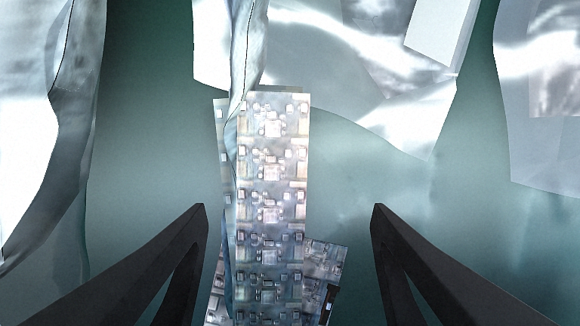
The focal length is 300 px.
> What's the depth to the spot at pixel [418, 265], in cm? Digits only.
7.9
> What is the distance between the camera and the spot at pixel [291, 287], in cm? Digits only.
16.0
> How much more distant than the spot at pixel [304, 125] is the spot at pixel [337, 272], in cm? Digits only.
2.4
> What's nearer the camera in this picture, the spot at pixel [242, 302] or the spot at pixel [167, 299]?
spot at pixel [167, 299]
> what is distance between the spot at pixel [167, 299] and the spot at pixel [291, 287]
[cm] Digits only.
7.7
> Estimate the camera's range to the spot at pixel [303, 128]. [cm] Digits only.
15.0
